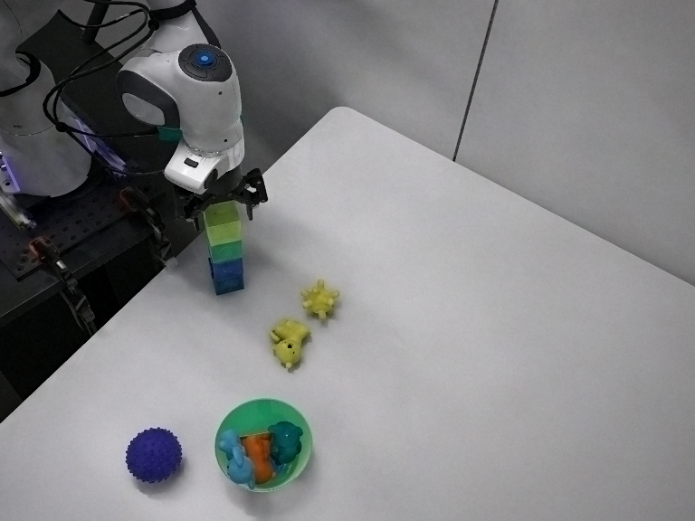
What's the z-distance of the green cube at (221, 256) from the camera (feet)? Roughly is fine. Format: JSON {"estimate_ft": 4}
Does the teal toy at (281, 445) surpass 0.08 feet in width? Format: JSON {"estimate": true}
Can you tell how far the yellow microbe shaped toy at (315, 303) is from the camera (feet)? Roughly is fine. Format: JSON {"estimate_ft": 4}
